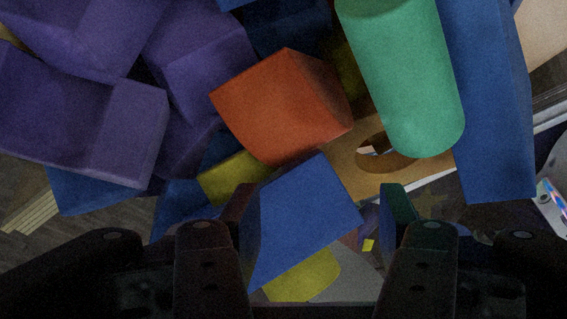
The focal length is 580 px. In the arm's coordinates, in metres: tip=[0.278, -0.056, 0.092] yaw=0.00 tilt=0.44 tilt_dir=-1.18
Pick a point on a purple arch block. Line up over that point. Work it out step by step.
Purple arch block: at (38, 129)
Where the gripper would land: (295, 108)
Offset right in the image ≈ -0.099 m
Offset up in the image ≈ -0.007 m
Image right, in the arm's axes = (cos(yaw), sin(yaw)) = (cos(0.00), sin(0.00)) = (1.000, 0.000)
Image up, in the arm's axes = (-sin(yaw), cos(yaw)) = (0.000, 1.000)
Move = offset right · image right + offset up · image up = -0.099 · (1.000, 0.000) + (-0.007) · (0.000, 1.000) = (-0.099, -0.007) m
New position = tip + move = (0.278, -0.056) + (-0.099, -0.007) = (0.179, -0.063) m
Length of the move = √((-0.099)² + (-0.007)²) = 0.099 m
Already lined up (within 0.02 m)? 0.099 ≥ 0.02, so no
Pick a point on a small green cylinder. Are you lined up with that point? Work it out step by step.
Small green cylinder: at (415, 121)
Where the gripper would land: (295, 108)
Offset right in the image ≈ 0.048 m
Offset up in the image ≈ -0.007 m
Image right, in the arm's axes = (cos(yaw), sin(yaw)) = (cos(0.00), sin(0.00)) = (1.000, 0.000)
Image up, in the arm's axes = (-sin(yaw), cos(yaw)) = (0.000, 1.000)
Move = offset right · image right + offset up · image up = 0.048 · (1.000, 0.000) + (-0.007) · (0.000, 1.000) = (0.048, -0.007) m
New position = tip + move = (0.278, -0.056) + (0.048, -0.007) = (0.326, -0.063) m
Length of the move = √(0.048² + (-0.007)²) = 0.049 m
Lined up (within 0.02 m)? 0.049 ≥ 0.02, so no
